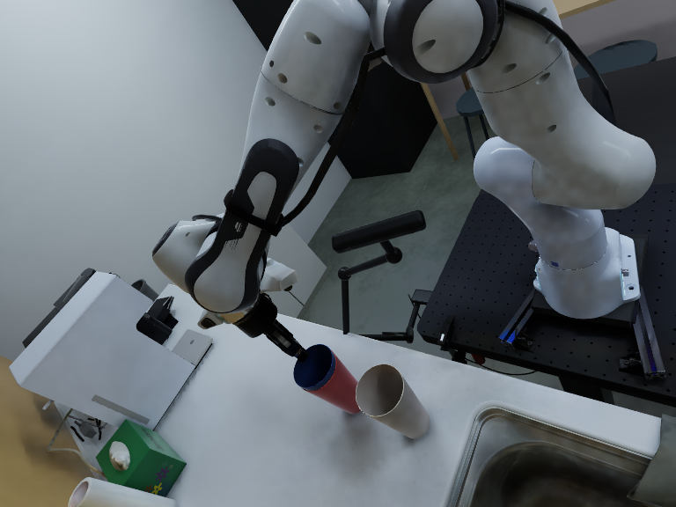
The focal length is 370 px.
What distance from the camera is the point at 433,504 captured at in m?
0.61

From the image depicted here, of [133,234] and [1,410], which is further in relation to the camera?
[133,234]

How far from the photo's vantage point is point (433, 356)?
0.79m

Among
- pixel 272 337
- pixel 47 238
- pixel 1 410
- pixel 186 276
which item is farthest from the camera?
pixel 47 238

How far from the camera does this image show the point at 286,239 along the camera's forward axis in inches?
93.56

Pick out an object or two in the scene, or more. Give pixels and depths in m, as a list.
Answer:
- white water dispenser (105, 373): 1.014 m
- red cup (347, 385): 0.736 m
- green tissue box (131, 467): 0.883 m

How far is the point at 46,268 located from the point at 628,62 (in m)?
2.85

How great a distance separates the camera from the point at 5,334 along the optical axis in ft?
5.62

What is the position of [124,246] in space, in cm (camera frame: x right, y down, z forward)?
(-117.4, -4.1, 204.8)

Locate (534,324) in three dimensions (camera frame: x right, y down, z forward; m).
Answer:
(0.440, 0.158, 0.832)

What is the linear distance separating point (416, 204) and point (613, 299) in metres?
1.91

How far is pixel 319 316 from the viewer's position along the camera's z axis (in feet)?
7.76

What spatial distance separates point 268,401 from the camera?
95.4 centimetres

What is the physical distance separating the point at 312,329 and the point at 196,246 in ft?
1.75

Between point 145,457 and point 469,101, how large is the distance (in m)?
2.22

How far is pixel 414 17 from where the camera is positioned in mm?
335

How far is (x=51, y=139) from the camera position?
1799 millimetres

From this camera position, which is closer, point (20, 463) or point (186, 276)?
point (186, 276)
